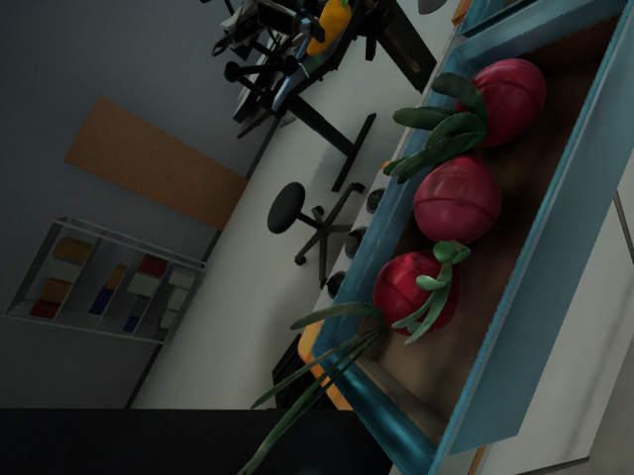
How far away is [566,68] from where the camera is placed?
0.534ft

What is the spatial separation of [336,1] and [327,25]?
2.8cm

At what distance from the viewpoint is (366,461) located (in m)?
0.19

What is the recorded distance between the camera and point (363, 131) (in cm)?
172.7

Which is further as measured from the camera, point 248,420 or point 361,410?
point 248,420

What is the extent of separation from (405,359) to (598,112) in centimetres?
17.5

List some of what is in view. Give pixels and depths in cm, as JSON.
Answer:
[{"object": "toy radish", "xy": [514, 106], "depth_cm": 14.6}, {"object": "stool", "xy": [290, 209], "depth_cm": 117.3}]

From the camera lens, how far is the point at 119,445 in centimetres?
12.0

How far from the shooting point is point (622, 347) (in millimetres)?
474

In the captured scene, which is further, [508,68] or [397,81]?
[397,81]

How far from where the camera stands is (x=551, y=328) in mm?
155

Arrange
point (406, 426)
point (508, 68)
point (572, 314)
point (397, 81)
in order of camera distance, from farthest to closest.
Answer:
1. point (397, 81)
2. point (572, 314)
3. point (508, 68)
4. point (406, 426)

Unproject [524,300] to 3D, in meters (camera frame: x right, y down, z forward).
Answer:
(0.103, 0.031, 0.122)

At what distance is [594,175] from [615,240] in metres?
0.29

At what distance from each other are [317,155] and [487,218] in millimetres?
2257

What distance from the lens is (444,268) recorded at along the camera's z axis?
0.453ft

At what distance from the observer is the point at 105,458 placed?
11.2 cm

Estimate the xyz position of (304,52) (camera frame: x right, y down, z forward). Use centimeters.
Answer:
(-4.1, -61.6, 82.0)
